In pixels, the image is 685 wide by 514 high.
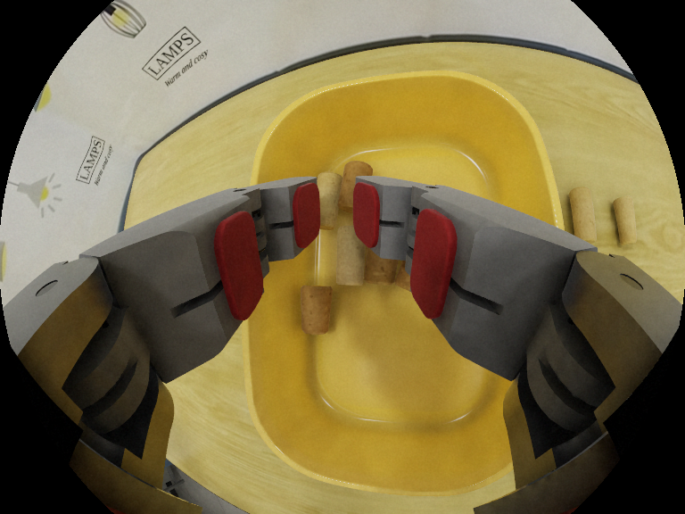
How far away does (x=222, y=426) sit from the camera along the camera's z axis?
199mm

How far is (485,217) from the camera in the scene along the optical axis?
0.152 ft

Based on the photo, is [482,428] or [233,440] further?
[233,440]

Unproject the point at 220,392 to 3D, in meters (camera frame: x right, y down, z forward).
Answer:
(-0.131, 0.145, 0.202)

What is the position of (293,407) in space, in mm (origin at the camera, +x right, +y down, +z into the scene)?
(-34, 106, 141)

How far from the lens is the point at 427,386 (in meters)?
0.143

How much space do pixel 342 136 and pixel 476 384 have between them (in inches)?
8.18

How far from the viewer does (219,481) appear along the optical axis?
7.72 inches

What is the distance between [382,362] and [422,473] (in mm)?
84

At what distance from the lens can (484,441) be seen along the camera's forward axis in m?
0.096

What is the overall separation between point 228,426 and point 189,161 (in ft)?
1.108

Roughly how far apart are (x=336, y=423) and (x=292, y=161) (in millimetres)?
197

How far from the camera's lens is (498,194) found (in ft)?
0.448

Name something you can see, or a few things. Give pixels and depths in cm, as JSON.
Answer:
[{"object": "brown cork", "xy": [319, 302], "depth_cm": 15.3}, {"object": "light beige cork", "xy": [350, 262], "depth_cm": 15.2}]

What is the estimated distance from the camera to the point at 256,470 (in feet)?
0.590

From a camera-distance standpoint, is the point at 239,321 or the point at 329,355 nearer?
the point at 239,321

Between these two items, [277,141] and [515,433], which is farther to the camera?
[277,141]

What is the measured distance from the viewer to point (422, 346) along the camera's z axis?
14.8cm
